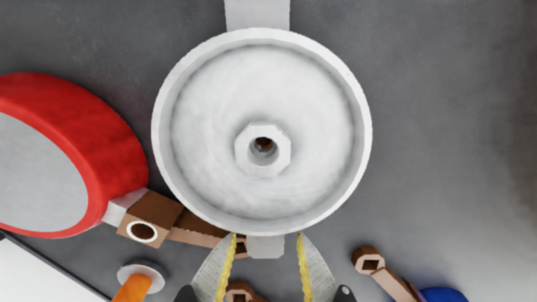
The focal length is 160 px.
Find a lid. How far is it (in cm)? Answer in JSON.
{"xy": [232, 87], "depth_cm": 8.7}
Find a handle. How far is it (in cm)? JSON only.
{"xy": [383, 276], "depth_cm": 18.7}
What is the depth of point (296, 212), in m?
0.114
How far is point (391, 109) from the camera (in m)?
0.133
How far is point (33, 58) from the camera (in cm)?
11.8
